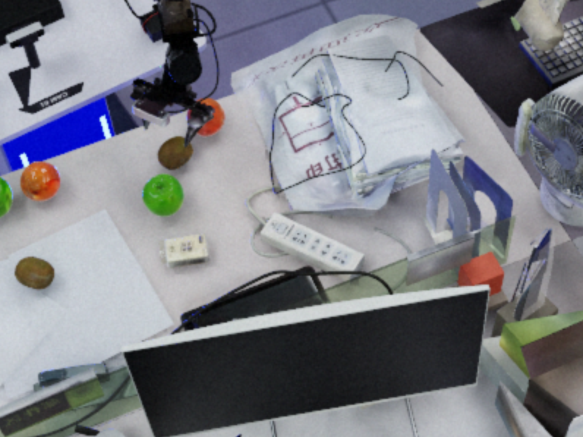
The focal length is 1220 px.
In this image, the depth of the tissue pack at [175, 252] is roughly 2.29 m.
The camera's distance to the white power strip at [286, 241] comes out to 2.29 m.
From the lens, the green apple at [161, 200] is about 2.31 m away.
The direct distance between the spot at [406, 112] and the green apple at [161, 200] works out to 0.50 m.
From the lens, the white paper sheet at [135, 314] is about 2.25 m away.
